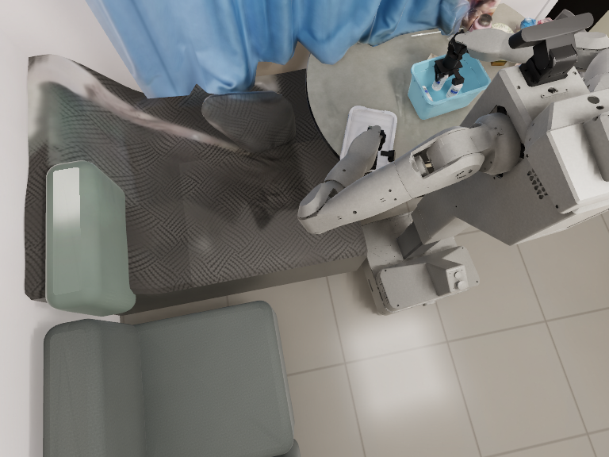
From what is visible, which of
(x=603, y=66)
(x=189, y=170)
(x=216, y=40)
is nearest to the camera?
(x=603, y=66)

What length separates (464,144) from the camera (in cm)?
91.9

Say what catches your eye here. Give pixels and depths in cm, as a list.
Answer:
- blue curtain [268,22]: 170.4 cm

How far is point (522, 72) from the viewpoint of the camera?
90.2 centimetres

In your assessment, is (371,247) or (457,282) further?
(371,247)

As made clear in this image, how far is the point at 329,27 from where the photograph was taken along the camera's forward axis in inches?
67.99

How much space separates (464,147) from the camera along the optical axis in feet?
3.004

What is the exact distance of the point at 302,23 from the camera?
179.4cm

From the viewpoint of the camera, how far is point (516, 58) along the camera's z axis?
4.539ft

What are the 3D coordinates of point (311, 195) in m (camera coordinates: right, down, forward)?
(0.021, -0.101, 1.172)

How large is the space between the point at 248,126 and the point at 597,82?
1.319 meters

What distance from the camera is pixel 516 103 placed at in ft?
2.918

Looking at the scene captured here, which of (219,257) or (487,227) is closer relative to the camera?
(487,227)

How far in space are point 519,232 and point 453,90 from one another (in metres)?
0.979

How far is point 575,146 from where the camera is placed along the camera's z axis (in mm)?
759

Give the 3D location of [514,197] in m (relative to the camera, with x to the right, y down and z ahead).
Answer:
(0.542, -0.079, 0.985)

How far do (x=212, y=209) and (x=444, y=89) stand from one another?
49.69 inches

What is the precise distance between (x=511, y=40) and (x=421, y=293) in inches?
47.74
